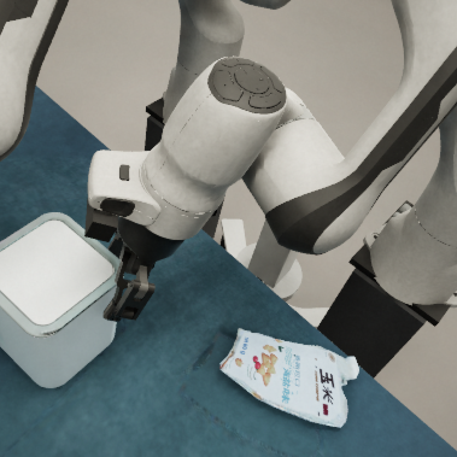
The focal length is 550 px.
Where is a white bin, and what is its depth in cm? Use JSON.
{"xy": [46, 361], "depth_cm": 65.4}
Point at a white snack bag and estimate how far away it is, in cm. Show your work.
Position in the image: (310, 394)
Endpoints: (227, 355), (343, 393)
Size in the image = sqrt((343 - 227)^2 + (393 - 355)^2) = 122 px
True size: about 16.9 cm
Depth = focal length * true size / size in the image = 550 * 16.9 / 122 = 76.2 cm
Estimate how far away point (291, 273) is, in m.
1.366
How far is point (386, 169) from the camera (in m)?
0.482
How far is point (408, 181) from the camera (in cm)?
219.3
